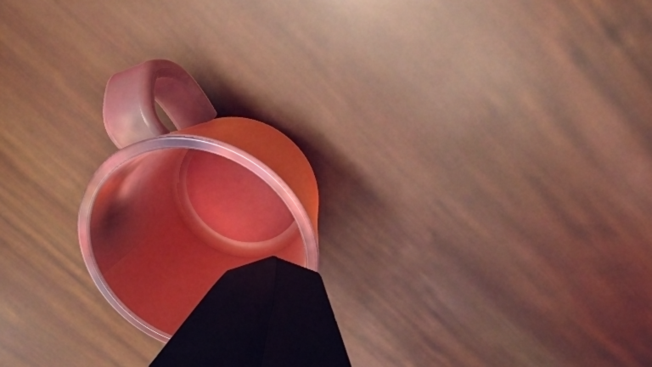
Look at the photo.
- Is it more than 400 millimetres from the camera to point (55, 254)? Format: JSON
- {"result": false}
- Who's farther from the camera here, point (88, 245) or point (193, 256)? Format: JSON
- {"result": "point (193, 256)"}
- What depth does the camera see the orange-red cup at pixel (192, 196) at? Measure in mm. Format: JSON
- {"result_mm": 158}
